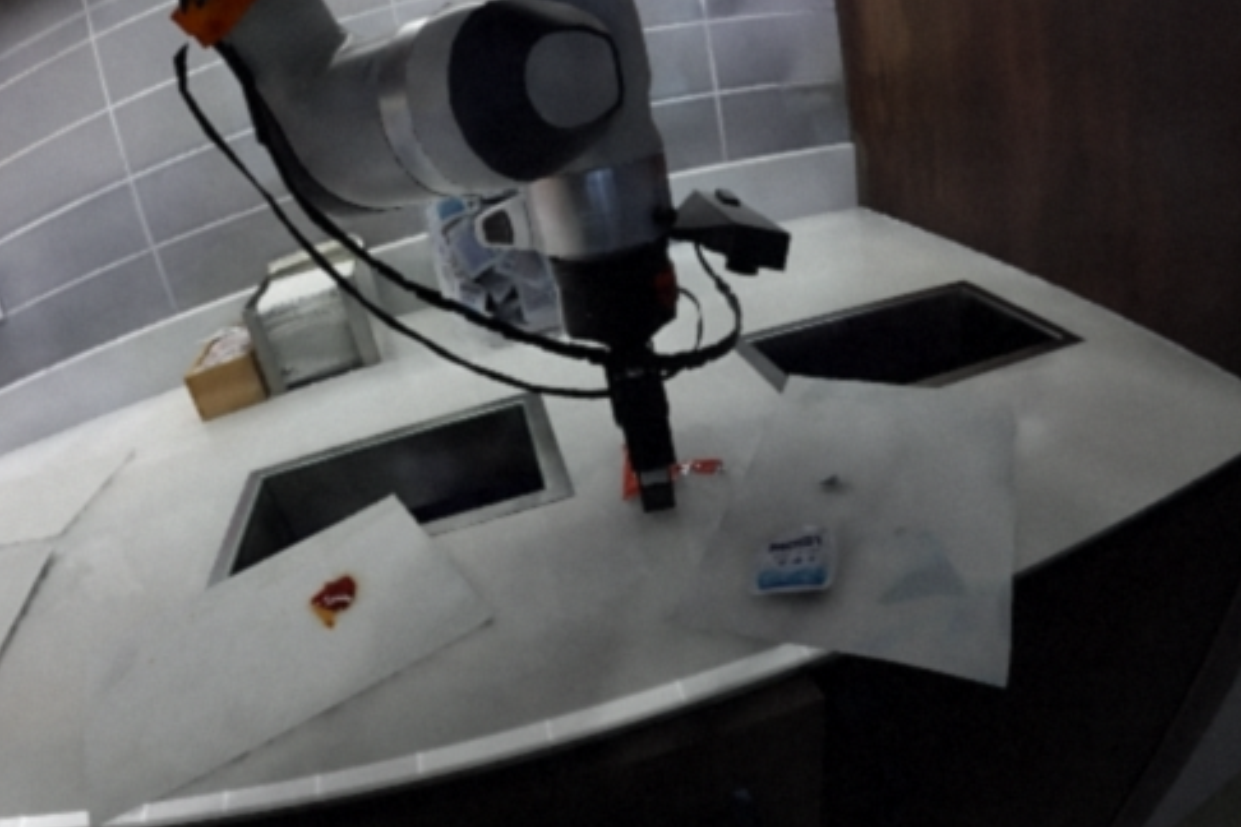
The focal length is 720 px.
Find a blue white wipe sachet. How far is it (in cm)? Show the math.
Position in the image: (774, 573)
Edge pixels: (751, 563), (837, 556)
Span in the image = √((837 − 751)² + (563 − 556)²) = 86 px
True span ≈ 4.9 cm
Distance = focal length × true span / span in the image = 720 × 4.9 / 86 = 41.0 cm
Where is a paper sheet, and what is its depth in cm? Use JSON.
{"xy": [930, 580], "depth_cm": 36.3}
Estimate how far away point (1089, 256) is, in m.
0.607
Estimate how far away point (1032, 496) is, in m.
0.404
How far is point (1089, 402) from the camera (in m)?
0.479
